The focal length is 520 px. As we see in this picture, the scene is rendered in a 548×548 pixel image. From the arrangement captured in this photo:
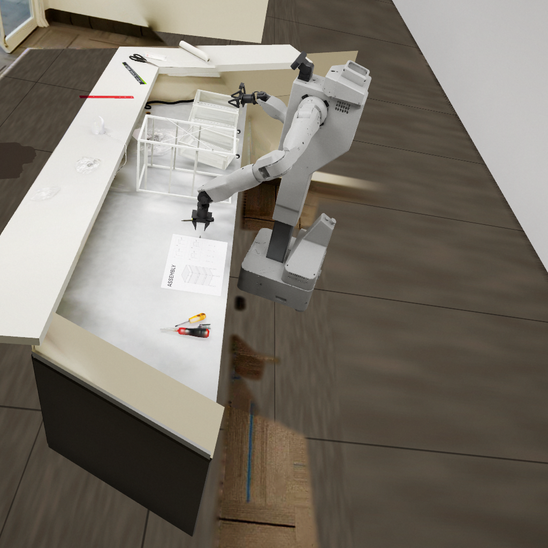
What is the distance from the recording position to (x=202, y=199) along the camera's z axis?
8.457 ft

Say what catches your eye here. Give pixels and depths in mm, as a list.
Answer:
- instruction sheet (191, 260): 2640 mm
- mesh drawer (214, 98): 3892 mm

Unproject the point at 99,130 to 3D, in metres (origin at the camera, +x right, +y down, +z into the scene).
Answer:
(-0.909, -0.745, 2.721)

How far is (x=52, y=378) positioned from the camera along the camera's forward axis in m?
2.112

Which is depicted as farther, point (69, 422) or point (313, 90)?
point (313, 90)

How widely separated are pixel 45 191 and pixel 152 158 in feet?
3.123

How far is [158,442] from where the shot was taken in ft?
6.608

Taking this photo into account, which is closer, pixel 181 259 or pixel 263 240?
pixel 181 259

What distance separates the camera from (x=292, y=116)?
2823mm

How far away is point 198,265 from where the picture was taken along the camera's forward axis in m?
2.624

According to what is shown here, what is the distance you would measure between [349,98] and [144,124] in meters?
1.120

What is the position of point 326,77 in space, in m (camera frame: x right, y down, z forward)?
(0.265, -0.994, 2.652)

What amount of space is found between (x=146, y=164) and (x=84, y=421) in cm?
139.2

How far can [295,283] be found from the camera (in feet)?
11.001

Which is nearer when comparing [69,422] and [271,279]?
[69,422]

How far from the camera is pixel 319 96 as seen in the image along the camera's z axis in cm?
271.4

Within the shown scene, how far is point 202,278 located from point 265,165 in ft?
2.066

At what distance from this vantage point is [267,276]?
3392 millimetres
